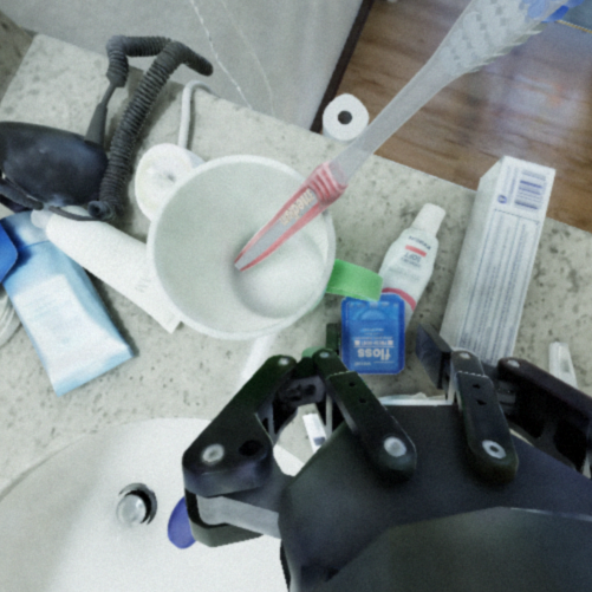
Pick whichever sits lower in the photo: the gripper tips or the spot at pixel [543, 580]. the spot at pixel [543, 580]
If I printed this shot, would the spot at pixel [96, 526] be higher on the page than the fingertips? no
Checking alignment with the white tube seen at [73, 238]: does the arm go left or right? left
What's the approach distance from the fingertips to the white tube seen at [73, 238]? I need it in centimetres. 0.6
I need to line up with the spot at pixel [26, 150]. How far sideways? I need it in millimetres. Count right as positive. -217
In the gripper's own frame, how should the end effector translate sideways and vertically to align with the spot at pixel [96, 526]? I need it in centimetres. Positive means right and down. -30.6, 27.9
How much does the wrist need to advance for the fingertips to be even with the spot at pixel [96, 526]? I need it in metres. 0.066
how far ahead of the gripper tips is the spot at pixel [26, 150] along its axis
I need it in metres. 0.016
